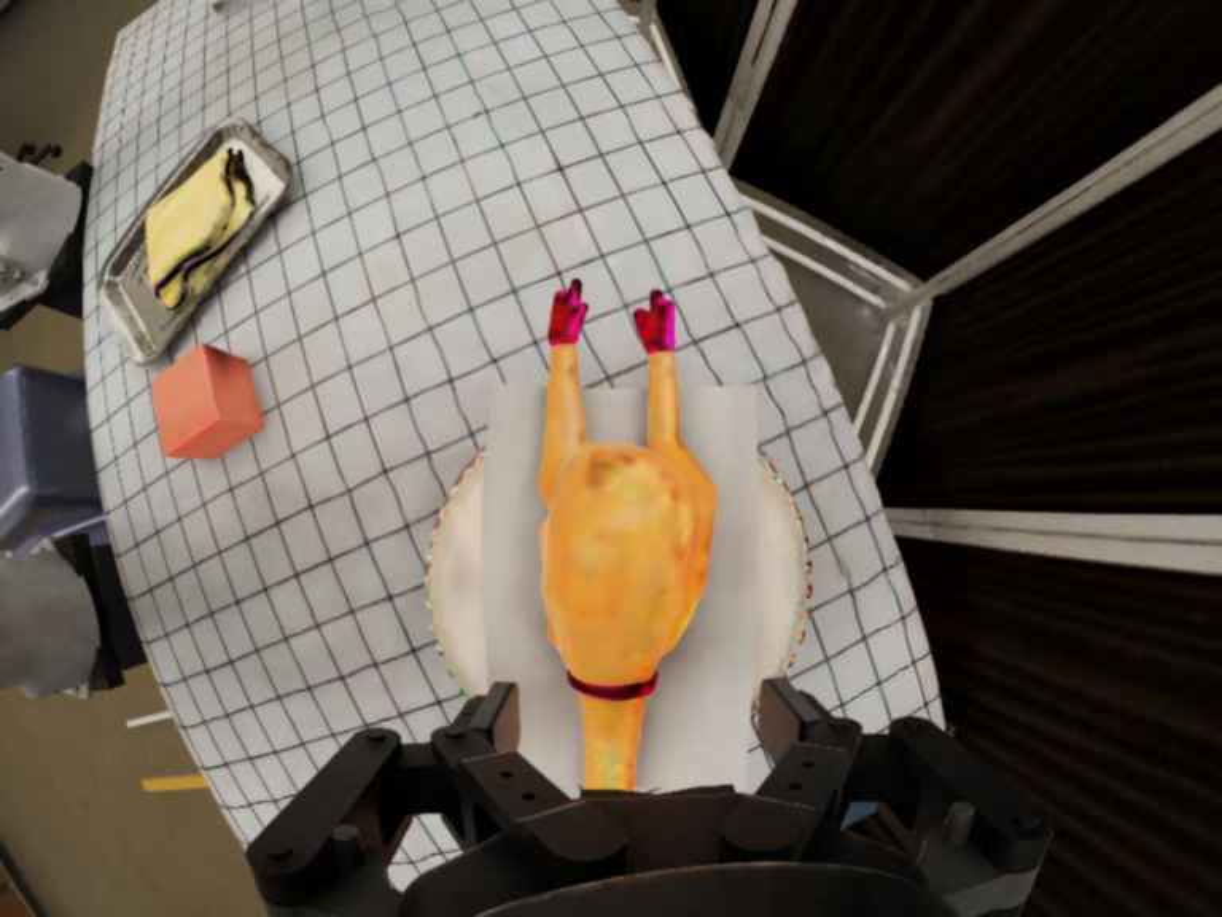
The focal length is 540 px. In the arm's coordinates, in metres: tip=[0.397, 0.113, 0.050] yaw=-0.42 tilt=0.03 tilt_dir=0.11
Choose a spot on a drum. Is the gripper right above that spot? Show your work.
Drum: at (459, 569)
Where the gripper would land: (630, 654)
Offset right in the picture ≈ -0.085 m
Offset up in the picture ≈ 0.029 m
Picture right, in the arm's axes = (cos(yaw), sin(yaw)) = (cos(-0.42), sin(-0.42)) = (0.913, -0.408)
Picture up, in the arm's axes = (-sin(yaw), cos(yaw)) = (0.408, 0.913)
Move = offset right × picture right + offset up × picture up = -0.085 × (0.913, -0.408) + 0.029 × (0.408, 0.913) = (-0.066, 0.061) m
Goal = tip + move = (0.397, 0.113) + (-0.066, 0.061) = (0.331, 0.174) m
Distance to move = √((-0.066)² + 0.061²) = 0.090 m
Lined up (within 0.02 m)? 0.090 ≥ 0.02, so no
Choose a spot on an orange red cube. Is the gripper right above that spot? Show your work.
Orange red cube: at (191, 414)
Where the gripper would land: (630, 654)
Offset right in the picture ≈ -0.334 m
Offset up in the picture ≈ 0.123 m
Picture right, in the arm's axes = (cos(yaw), sin(yaw)) = (cos(-0.42), sin(-0.42)) = (0.913, -0.408)
Picture up, in the arm's axes = (-sin(yaw), cos(yaw)) = (0.408, 0.913)
Move = offset right × picture right + offset up × picture up = -0.334 × (0.913, -0.408) + 0.123 × (0.408, 0.913) = (-0.255, 0.249) m
Goal = tip + move = (0.397, 0.113) + (-0.255, 0.249) = (0.142, 0.362) m
Distance to move = √((-0.255)² + 0.249²) = 0.356 m
Lined up (within 0.02 m)? 0.356 ≥ 0.02, so no
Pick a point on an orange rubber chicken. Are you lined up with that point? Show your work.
Orange rubber chicken: at (638, 526)
Where the gripper would land: (630, 654)
Offset right in the picture ≈ 0.002 m
Offset up in the picture ≈ 0.057 m
Picture right, in the arm's axes = (cos(yaw), sin(yaw)) = (cos(-0.42), sin(-0.42)) = (0.913, -0.408)
Picture up, in the arm's axes = (-sin(yaw), cos(yaw)) = (0.408, 0.913)
Move = offset right × picture right + offset up × picture up = 0.002 × (0.913, -0.408) + 0.057 × (0.408, 0.913) = (0.025, 0.051) m
Goal = tip + move = (0.397, 0.113) + (0.025, 0.051) = (0.422, 0.164) m
Distance to move = √(0.025² + 0.051²) = 0.057 m
Lined up (within 0.02 m)? 0.057 ≥ 0.02, so no
